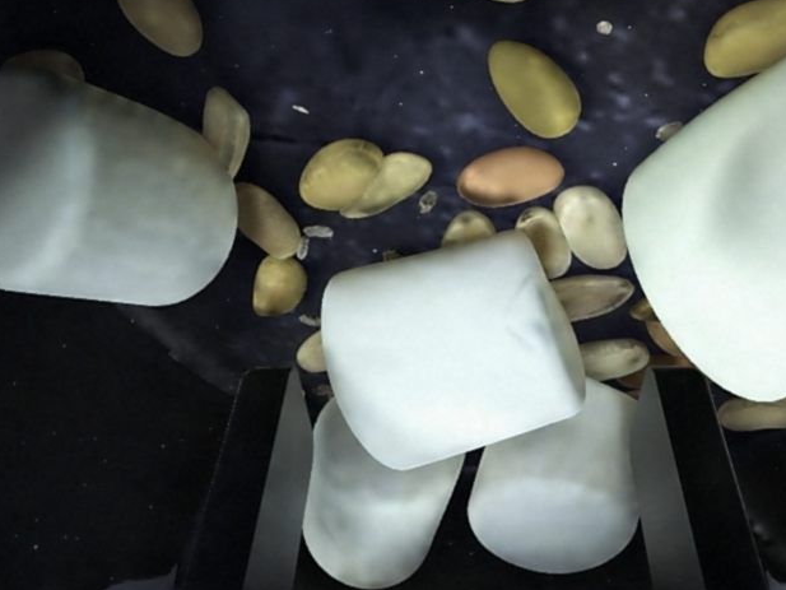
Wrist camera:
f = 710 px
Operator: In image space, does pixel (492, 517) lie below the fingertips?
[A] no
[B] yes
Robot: B
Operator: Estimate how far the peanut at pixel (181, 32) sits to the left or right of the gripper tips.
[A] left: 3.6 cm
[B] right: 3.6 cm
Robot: A
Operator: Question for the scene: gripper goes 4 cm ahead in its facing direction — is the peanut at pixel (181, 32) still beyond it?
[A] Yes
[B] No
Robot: B
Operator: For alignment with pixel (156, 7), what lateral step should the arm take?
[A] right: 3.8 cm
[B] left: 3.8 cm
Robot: B
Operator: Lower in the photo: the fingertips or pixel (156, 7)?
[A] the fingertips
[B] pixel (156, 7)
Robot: A
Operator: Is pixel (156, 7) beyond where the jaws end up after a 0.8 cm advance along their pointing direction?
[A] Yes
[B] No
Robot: A
